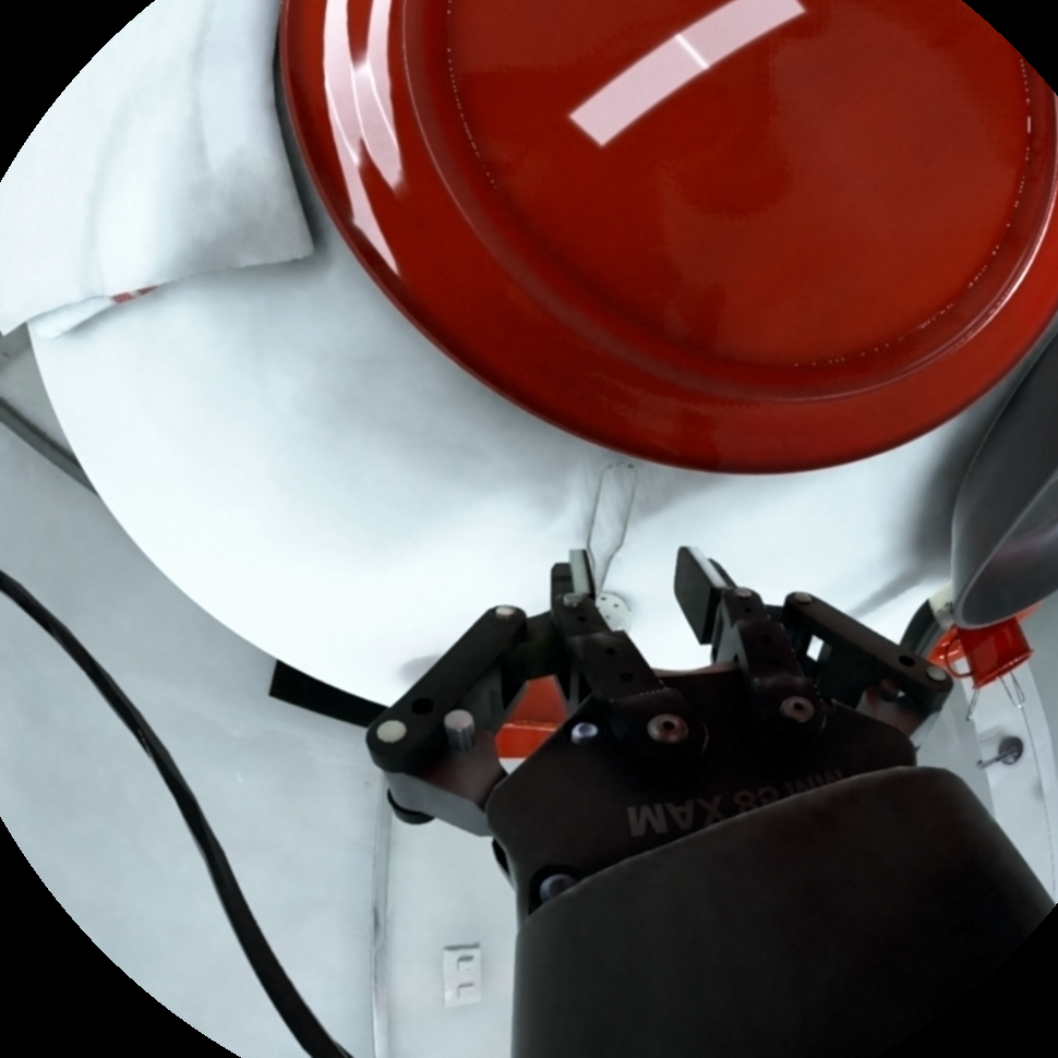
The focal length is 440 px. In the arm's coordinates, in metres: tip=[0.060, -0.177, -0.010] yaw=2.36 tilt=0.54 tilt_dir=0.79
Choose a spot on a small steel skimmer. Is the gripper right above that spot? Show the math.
Small steel skimmer: at (616, 620)
Where the gripper would land: (620, 497)
Offset right in the image: about 0.010 m
Offset up in the image: about -0.102 m
Image right, in the arm's axes = (cos(yaw), sin(yaw)) = (cos(2.36), sin(2.36)) = (-0.710, 0.704)
Image up, in the arm's axes = (-sin(yaw), cos(yaw)) = (-0.704, -0.710)
Move = offset right * image right + offset up * image up = 0.010 * (-0.710, 0.704) + (-0.102) * (-0.704, -0.710) = (0.065, 0.079) m
Target = tip + move = (0.060, -0.177) + (0.065, 0.079) = (0.125, -0.098) m
Length of the move = sqrt(0.065^2 + 0.079^2) = 0.102 m
Lined up (within 0.02 m)? 0.102 >= 0.02, so no
